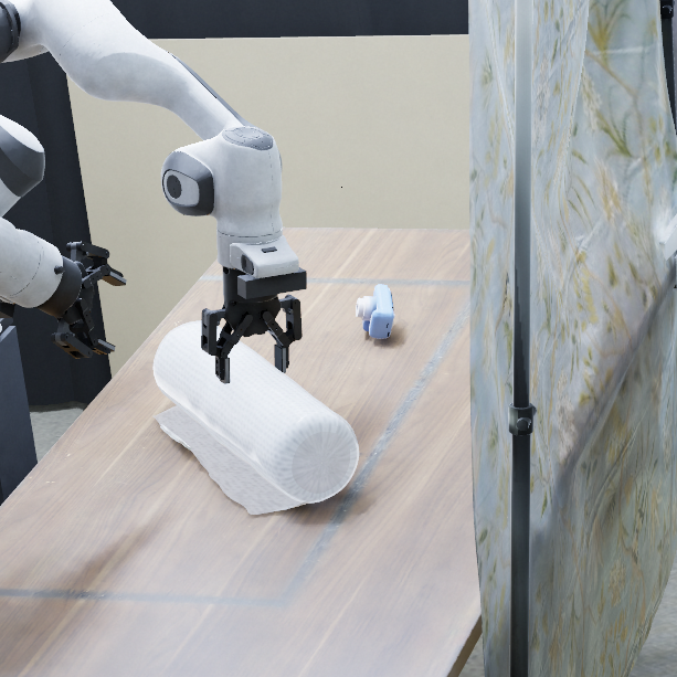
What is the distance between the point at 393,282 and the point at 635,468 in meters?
0.509

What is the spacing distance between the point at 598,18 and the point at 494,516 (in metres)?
1.191

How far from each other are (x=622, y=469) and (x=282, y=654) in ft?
2.981

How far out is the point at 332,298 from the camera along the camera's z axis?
5.006 m

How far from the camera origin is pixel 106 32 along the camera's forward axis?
448.9 cm

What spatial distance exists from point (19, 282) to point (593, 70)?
108.8cm

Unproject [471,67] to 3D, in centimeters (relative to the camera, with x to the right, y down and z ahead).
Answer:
(14.7, -30.0, 366.9)

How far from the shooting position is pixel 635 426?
187.78 inches

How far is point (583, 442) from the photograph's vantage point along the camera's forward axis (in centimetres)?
447.3

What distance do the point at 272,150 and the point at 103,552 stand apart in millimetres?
574

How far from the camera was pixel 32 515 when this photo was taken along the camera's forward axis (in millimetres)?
4411

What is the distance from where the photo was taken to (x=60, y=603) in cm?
416.0

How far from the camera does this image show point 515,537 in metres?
3.766

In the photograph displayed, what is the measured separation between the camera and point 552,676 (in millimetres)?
4302

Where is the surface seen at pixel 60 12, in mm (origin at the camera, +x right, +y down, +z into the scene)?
(-378, -443, 4507)

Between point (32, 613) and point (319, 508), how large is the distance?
424mm

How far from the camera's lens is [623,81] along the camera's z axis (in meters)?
4.917

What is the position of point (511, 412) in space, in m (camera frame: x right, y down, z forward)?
(0.195, 0.083, 3.712)
